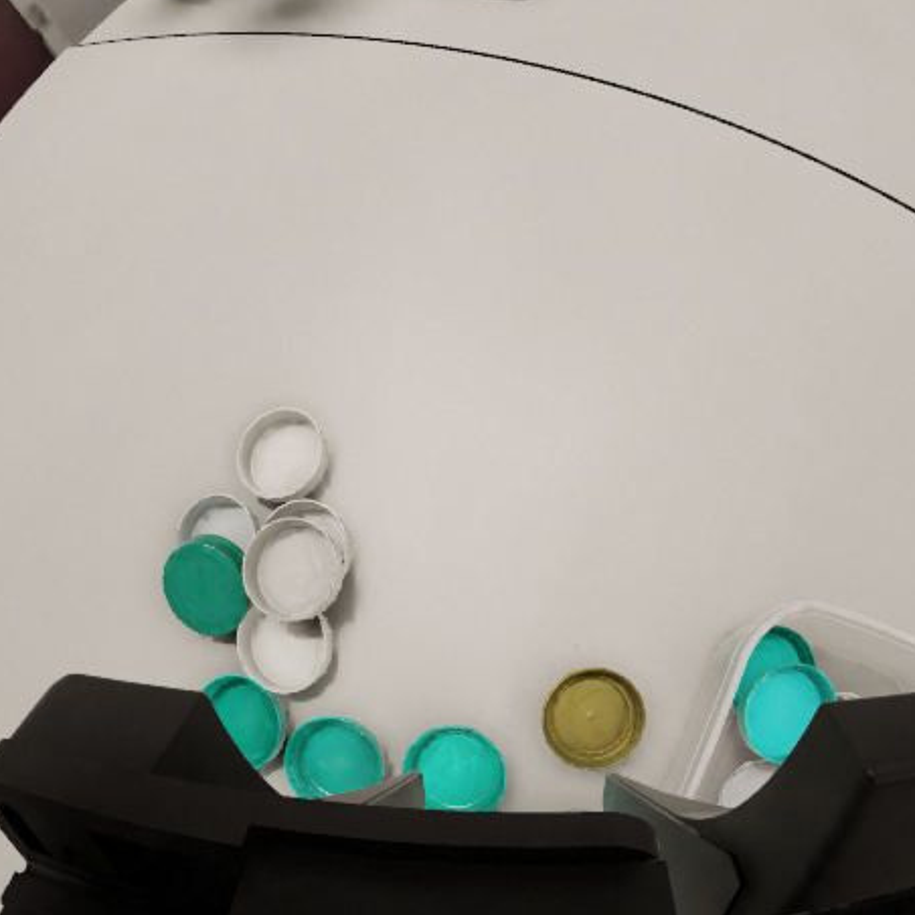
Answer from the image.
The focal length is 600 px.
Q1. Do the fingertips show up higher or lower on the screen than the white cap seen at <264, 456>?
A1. lower

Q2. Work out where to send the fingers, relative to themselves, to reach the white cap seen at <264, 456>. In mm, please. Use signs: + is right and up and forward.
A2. -112, +48, +133

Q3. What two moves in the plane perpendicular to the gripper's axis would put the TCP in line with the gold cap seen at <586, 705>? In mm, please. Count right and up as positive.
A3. +27, -38

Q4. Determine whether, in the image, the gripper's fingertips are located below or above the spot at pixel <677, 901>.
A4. above

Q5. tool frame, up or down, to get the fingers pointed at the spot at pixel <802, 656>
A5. down

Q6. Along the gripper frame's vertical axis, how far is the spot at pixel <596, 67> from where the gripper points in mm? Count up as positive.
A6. +254

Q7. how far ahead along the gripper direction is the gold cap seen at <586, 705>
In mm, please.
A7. 72

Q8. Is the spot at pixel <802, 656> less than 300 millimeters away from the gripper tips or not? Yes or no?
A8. yes

